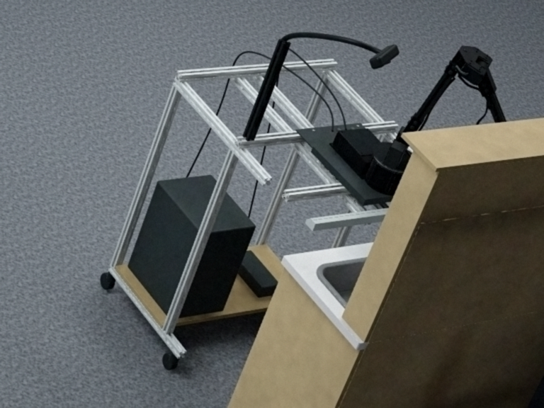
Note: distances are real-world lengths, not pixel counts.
Question: What is the direct line distance between point (30, 276) and point (537, 343)? No need to be exact. Say it as you would aloud.
Answer: one hundred twenty-eight centimetres

Question: Farther one, point (489, 229) or point (3, 304)?
Answer: point (3, 304)

Question: Based on this photo, what's the distance between point (277, 407) and point (190, 336)? No need to be exact. Say it as you would aloud.
Answer: seventy-two centimetres

Question: What distance separates point (489, 229) from point (77, 279)? No need to be exact. Say it as you would aloud.
Answer: one hundred thirty-three centimetres

Question: Estimate depth: point (77, 279). No need to be exact. Say it as you would aloud.
Answer: five hundred nine centimetres

